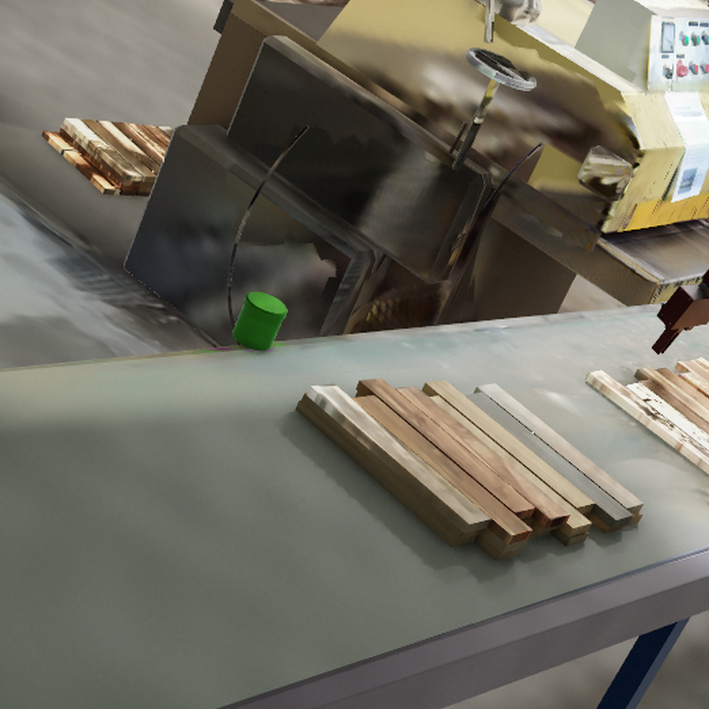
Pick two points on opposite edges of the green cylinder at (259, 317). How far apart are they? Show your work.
Actual size: about 9.8 cm
Edge pixels: (246, 347), (270, 296)
Apparent size = sqrt((270 - 246)^2 + (347 - 296)^2) = 56 px
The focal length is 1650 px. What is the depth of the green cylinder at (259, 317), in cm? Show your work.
Depth = focal length * actual size / apparent size = 1650 * 9.8 / 56 = 288.8 cm
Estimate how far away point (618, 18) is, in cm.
407.4
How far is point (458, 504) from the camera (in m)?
2.486
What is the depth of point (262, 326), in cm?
273.5
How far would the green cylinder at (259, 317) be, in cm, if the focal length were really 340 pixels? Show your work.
Depth = focal length * actual size / apparent size = 340 * 9.8 / 56 = 59.5 cm
